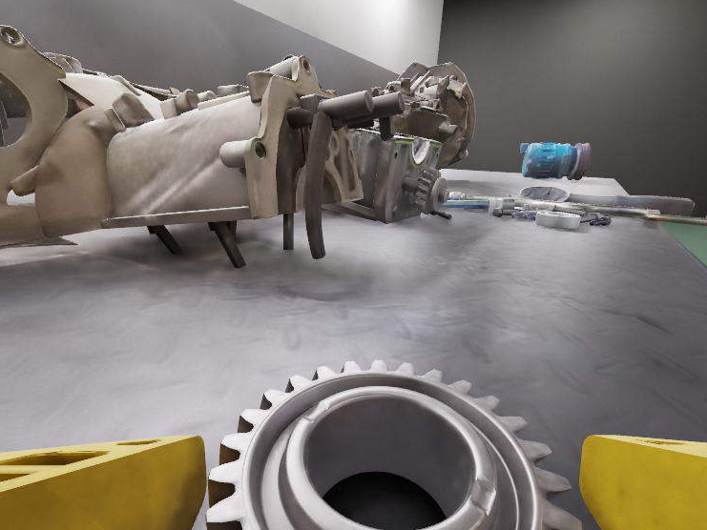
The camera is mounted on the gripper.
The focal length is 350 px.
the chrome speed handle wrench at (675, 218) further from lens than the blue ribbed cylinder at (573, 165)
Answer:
No
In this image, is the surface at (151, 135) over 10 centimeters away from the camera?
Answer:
Yes
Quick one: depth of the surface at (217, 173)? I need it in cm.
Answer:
22.2 centimeters or so.
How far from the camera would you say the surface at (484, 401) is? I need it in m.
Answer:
0.081 meters, roughly.
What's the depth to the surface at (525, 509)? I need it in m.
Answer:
0.057 meters.
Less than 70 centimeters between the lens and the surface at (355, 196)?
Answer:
Yes
